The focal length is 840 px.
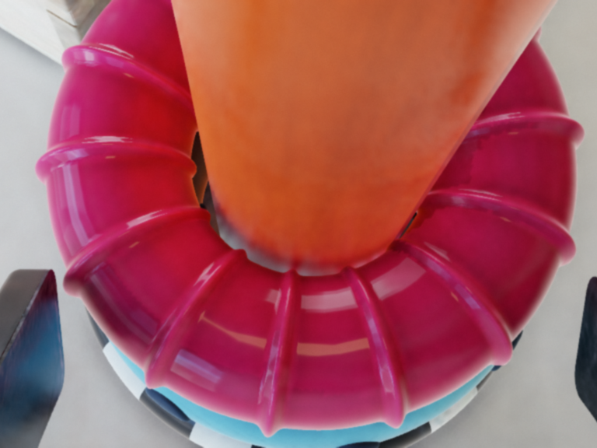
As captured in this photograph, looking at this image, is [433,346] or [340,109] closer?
[340,109]

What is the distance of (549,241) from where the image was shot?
137 mm

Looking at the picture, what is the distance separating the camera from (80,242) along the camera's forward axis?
0.134 metres

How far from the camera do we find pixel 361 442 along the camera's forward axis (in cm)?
16.1

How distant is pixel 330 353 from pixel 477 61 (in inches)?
2.71

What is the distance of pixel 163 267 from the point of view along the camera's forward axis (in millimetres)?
131

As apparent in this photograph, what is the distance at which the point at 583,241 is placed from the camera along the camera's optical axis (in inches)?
8.60

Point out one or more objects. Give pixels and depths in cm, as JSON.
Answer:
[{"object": "pink ring", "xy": [340, 365], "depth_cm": 12.9}]

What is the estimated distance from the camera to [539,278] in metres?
0.137

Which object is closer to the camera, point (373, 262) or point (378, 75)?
point (378, 75)

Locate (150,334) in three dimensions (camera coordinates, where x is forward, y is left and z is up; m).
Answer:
(0.131, 0.023, -0.017)

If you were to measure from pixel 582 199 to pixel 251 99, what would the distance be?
161 millimetres

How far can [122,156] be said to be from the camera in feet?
0.446

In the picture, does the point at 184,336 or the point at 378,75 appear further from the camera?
the point at 184,336

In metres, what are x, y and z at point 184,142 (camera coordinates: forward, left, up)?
(0.146, 0.020, 0.014)

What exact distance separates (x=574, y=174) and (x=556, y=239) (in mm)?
13

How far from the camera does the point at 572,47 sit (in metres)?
0.232
